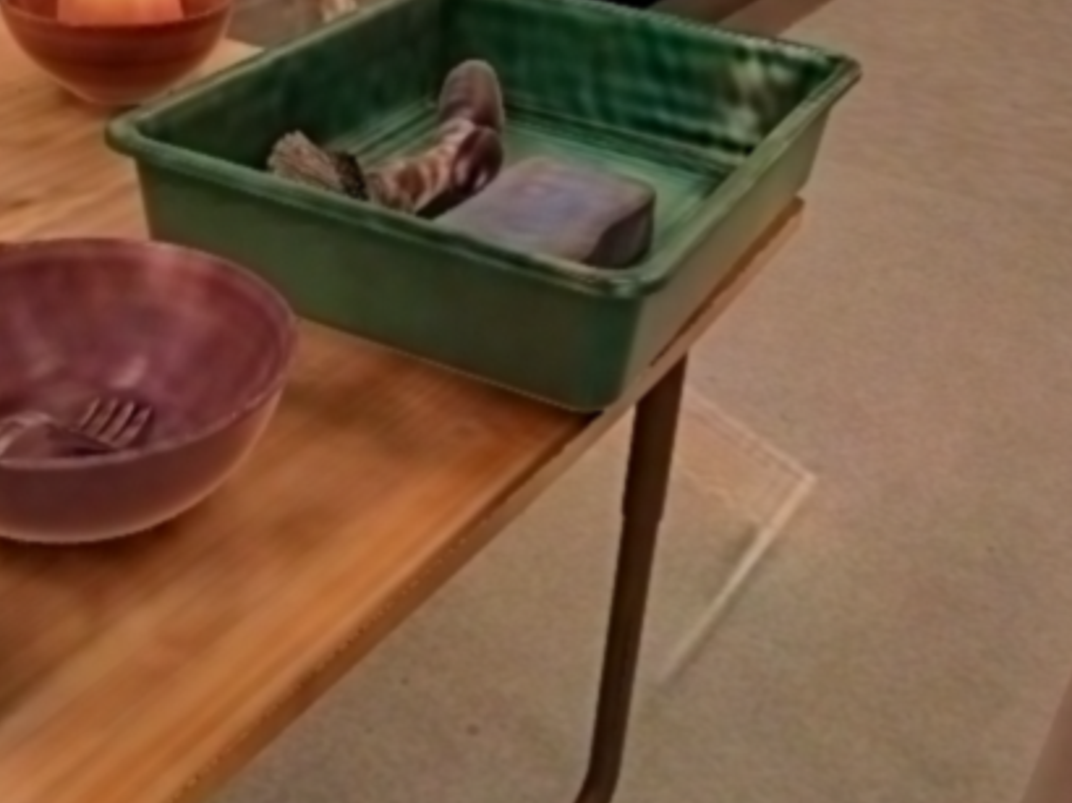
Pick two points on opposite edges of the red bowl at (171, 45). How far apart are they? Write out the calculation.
Physical size ≈ 12.5 cm
Edge pixels: (8, 30), (227, 30)
Apparent size = 227 − 8 = 219 px
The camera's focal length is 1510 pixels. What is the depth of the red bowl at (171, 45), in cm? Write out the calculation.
Distance = focal length × physical size / apparent size = 1510 × 12.5 / 219 = 86.2 cm
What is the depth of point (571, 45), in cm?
89.3
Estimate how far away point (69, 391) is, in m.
0.594
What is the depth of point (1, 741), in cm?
45.3
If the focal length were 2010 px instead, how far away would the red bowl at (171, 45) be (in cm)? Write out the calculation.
Distance = focal length × physical size / apparent size = 2010 × 12.5 / 219 = 114.7 cm
